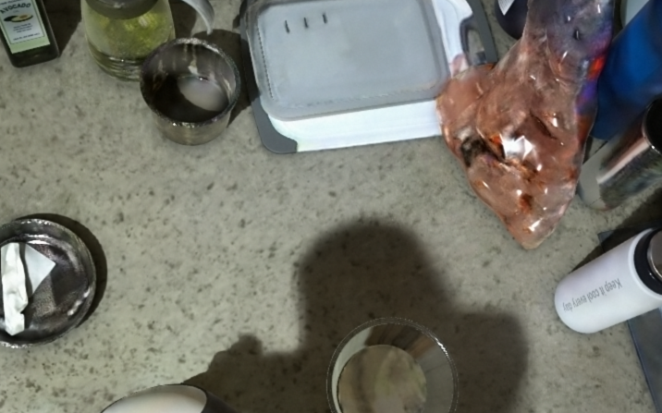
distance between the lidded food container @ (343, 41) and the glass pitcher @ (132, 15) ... 11 inches
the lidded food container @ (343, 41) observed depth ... 42 inches
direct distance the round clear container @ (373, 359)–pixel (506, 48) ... 17 inches
